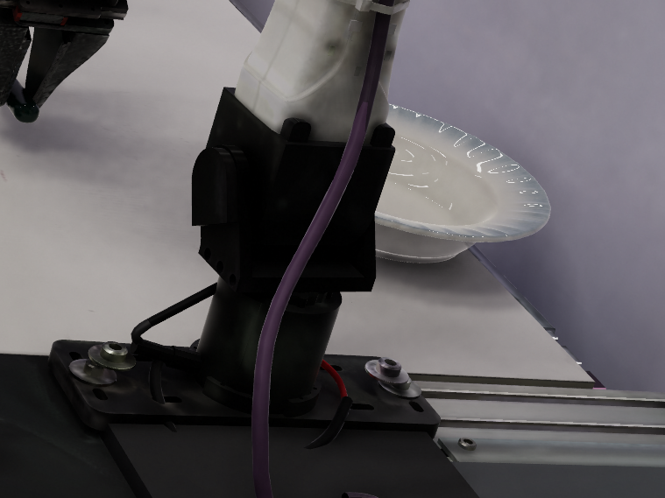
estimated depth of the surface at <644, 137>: 1.39 metres.
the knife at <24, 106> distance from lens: 1.35 metres.
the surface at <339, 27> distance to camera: 1.05 metres.
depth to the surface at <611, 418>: 1.27 metres.
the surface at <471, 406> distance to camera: 1.23 metres.
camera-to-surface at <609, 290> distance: 1.41 metres.
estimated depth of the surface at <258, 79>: 1.08 metres.
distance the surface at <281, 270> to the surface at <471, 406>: 0.19 metres.
